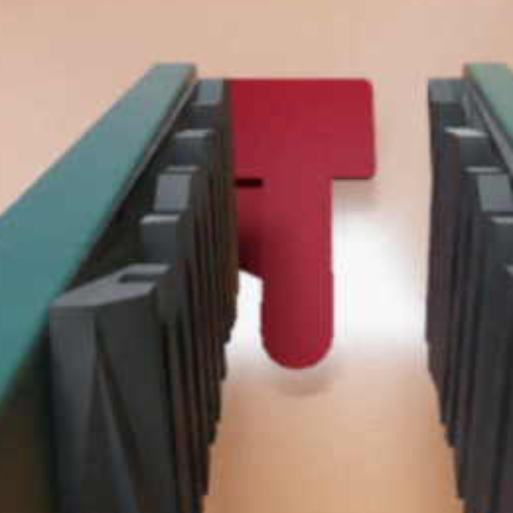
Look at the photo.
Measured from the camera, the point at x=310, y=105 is 0.098 m away.
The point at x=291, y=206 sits 0.013 m from the gripper's fingertips.
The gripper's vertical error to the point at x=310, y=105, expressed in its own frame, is 0.002 m up.
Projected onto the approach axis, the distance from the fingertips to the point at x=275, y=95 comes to 0.021 m.
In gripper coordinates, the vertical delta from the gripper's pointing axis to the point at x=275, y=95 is 0.003 m up.
